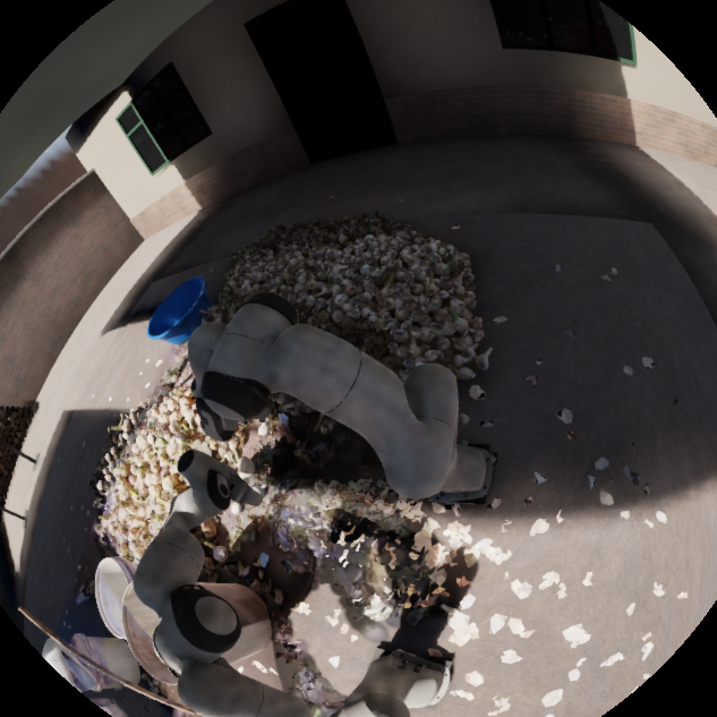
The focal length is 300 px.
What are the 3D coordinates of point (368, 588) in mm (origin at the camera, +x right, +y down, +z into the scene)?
(27, 599, 617)

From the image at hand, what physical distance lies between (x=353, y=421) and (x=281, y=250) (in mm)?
1381

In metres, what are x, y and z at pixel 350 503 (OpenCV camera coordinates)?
(-0.023, 0.422, 0.800)

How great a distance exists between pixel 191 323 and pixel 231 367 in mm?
1438

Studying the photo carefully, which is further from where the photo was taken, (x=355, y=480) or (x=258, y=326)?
(x=355, y=480)

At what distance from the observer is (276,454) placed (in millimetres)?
976

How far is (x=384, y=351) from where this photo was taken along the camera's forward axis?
99.1cm

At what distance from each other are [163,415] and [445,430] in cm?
114.7

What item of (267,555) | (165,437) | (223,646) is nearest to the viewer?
(223,646)

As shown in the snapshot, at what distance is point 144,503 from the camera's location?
0.963 m

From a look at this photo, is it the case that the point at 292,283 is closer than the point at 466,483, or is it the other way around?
the point at 466,483

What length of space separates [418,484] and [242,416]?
0.283m

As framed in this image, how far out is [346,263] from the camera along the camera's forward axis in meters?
1.358

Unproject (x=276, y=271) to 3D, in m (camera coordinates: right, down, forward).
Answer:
(-0.428, -0.459, 1.484)

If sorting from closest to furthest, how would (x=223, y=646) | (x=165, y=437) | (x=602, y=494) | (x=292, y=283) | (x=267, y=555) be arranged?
(x=223, y=646)
(x=602, y=494)
(x=267, y=555)
(x=165, y=437)
(x=292, y=283)

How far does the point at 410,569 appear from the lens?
63.4 cm

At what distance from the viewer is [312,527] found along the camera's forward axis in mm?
771

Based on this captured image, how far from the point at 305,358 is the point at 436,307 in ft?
2.389

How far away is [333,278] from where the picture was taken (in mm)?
1229

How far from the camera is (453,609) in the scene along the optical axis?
21.47 inches

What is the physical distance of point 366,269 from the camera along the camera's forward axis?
119.1cm

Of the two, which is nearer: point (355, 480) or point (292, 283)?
point (355, 480)

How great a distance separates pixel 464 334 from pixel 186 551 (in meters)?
0.950
